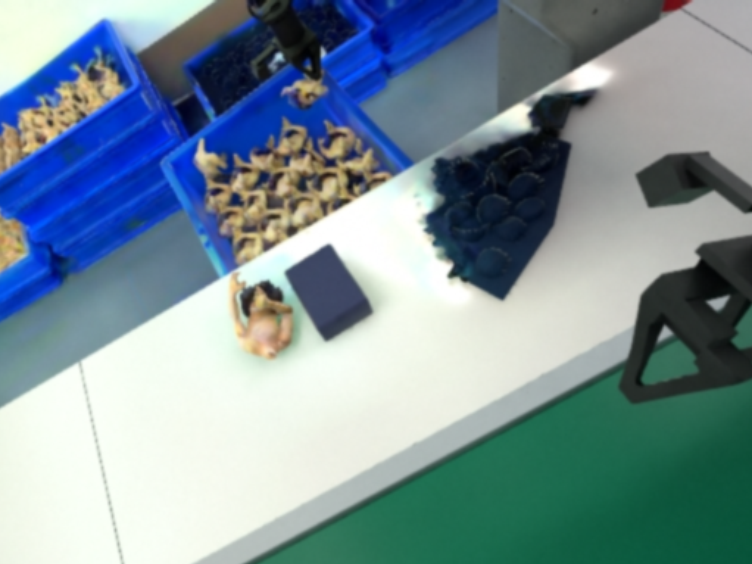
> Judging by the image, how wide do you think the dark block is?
7.4 centimetres
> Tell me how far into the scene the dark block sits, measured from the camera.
65.8 centimetres
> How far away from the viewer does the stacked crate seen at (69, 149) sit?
164.5 centimetres
